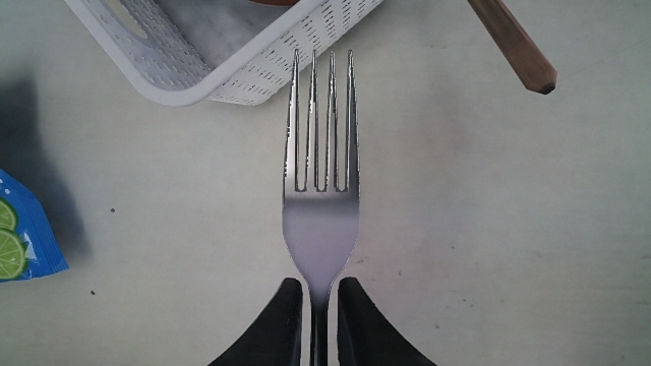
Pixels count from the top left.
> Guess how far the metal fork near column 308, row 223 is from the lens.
12.3cm from the camera.
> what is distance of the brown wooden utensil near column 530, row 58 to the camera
I'd estimate 9.0cm.
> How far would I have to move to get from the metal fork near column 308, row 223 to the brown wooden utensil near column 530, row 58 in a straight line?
Around 7.4cm.
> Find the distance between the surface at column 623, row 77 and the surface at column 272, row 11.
About 19.3cm.
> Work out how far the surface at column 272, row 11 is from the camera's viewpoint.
Around 22.3cm.
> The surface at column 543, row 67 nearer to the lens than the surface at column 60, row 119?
Yes.
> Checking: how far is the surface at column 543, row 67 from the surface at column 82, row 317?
Somewhere around 27.7cm.
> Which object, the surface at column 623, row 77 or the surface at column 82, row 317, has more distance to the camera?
Farther: the surface at column 82, row 317
